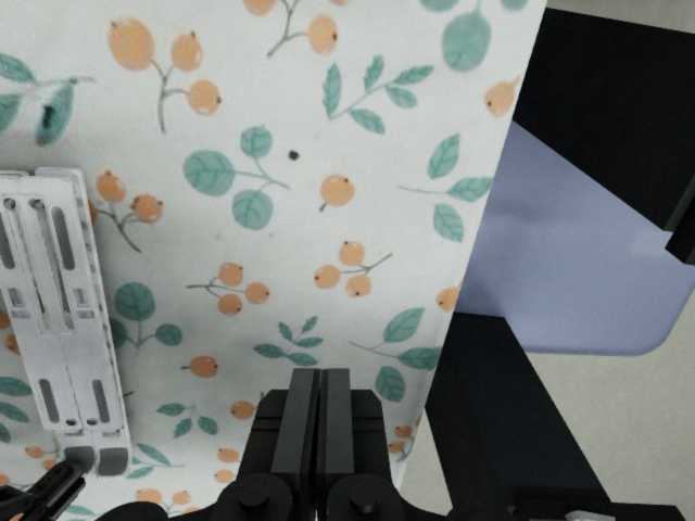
The estimated depth of the white stand at pixel x=37, y=244 from the camera is 331mm.
The camera depth at point x=178, y=215 is 361mm.
The white stand at pixel x=37, y=244 lies at a distance from point x=640, y=227 of about 880mm.
Ranking point x=135, y=272 and point x=635, y=295 by depth, the farther comes out as point x=635, y=295.
The camera sees point x=640, y=227 at a depth of 857mm.
